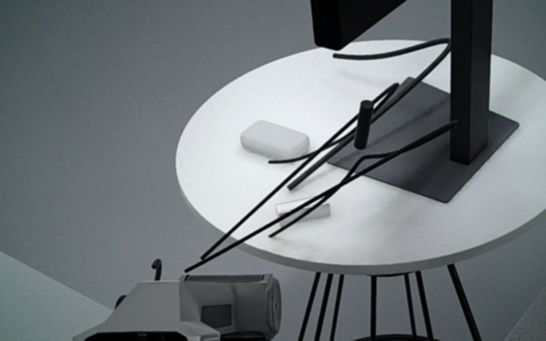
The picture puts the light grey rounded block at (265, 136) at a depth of 142 cm.
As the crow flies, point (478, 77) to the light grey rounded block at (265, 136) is 33 cm.
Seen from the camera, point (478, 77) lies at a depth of 127 cm.
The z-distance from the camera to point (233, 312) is 85 cm.
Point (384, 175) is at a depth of 134 cm.
